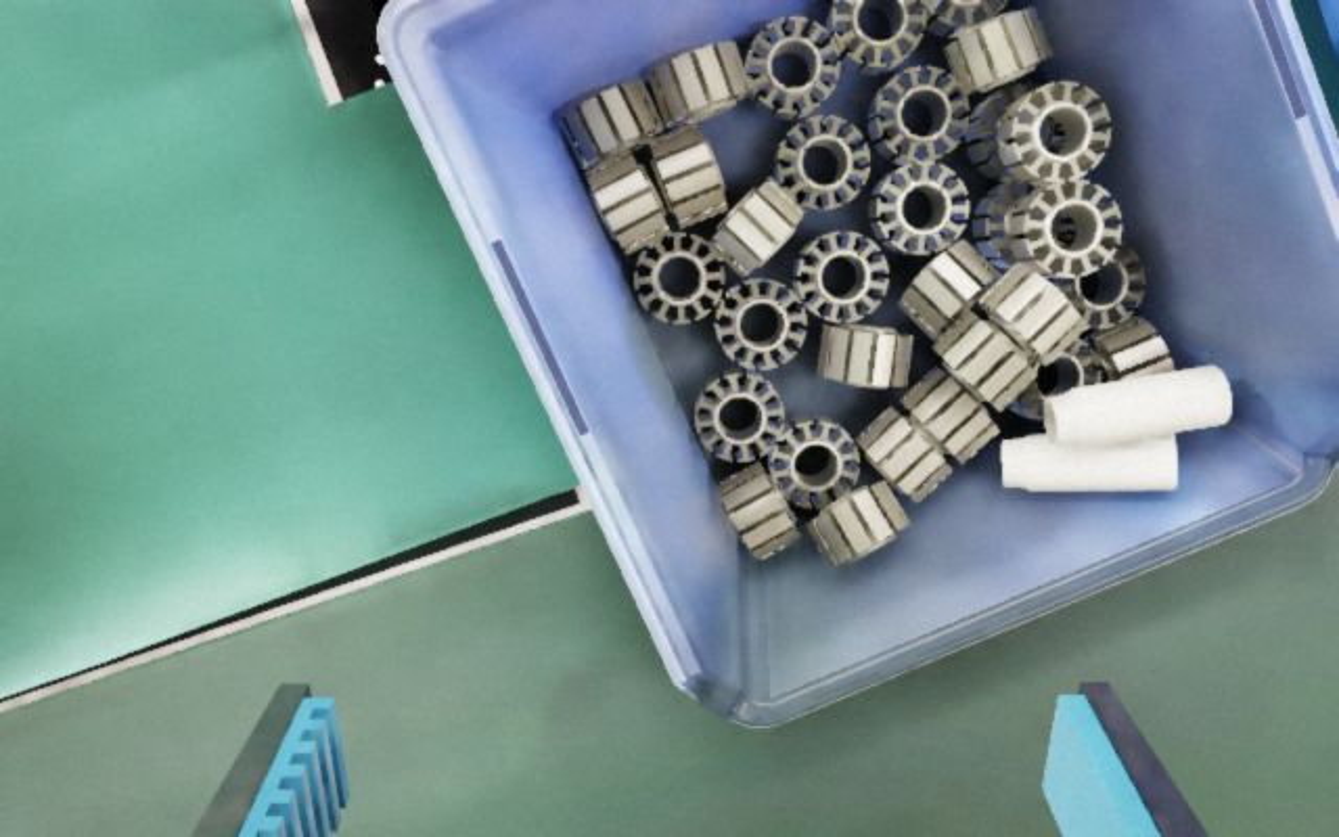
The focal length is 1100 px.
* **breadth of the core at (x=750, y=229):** 1 cm.
